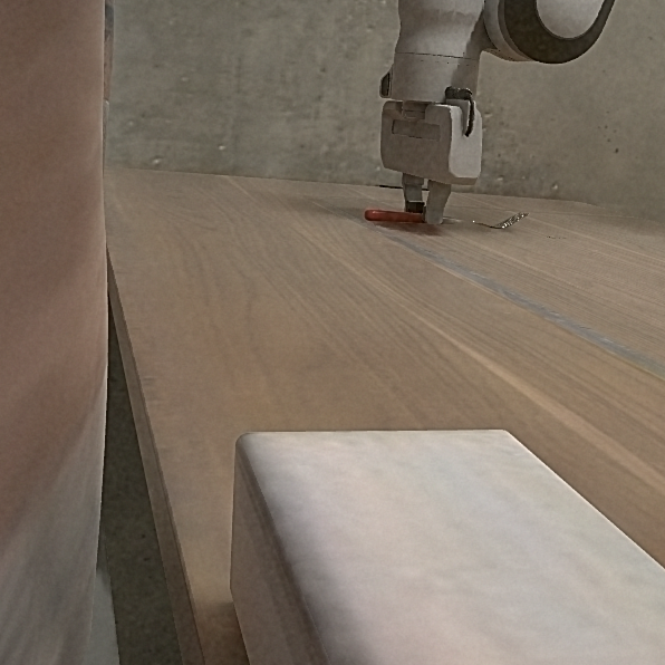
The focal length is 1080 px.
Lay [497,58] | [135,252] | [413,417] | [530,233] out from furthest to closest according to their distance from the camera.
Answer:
1. [497,58]
2. [530,233]
3. [135,252]
4. [413,417]

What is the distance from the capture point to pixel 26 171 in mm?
202

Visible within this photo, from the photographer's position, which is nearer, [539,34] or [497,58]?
[539,34]

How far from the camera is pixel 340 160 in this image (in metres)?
1.600

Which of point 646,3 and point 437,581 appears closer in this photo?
point 437,581

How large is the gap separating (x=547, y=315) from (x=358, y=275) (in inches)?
6.19

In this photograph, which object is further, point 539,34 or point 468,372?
point 539,34

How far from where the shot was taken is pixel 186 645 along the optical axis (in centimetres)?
27.9

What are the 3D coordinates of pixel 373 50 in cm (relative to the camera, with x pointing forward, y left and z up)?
(157.6, -6.0, 40.3)

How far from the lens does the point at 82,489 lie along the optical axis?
282mm

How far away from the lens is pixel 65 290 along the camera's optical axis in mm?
235

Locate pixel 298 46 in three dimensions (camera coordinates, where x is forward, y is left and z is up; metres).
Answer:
(1.553, 0.046, 0.402)

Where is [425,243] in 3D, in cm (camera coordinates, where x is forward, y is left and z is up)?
(101.0, -8.7, 8.2)

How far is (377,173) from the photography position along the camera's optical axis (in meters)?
1.616

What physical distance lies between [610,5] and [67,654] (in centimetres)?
90.4

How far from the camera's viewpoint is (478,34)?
1105mm

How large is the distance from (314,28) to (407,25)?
0.480 metres

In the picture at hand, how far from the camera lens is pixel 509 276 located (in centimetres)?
85.7

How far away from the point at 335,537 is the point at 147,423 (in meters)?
0.226

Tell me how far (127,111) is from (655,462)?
1.235 metres

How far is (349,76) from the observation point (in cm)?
157.7

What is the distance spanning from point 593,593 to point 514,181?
1522mm

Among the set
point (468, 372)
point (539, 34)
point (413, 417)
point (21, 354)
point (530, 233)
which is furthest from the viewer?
point (530, 233)
